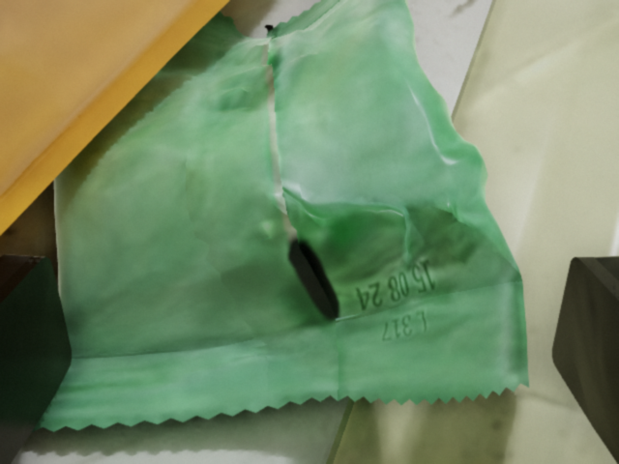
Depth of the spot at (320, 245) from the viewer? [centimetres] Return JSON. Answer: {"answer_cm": 9}
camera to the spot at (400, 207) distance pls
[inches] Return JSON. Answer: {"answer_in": 3}
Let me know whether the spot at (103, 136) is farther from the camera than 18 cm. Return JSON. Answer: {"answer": false}
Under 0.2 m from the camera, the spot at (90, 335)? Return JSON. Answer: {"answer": true}
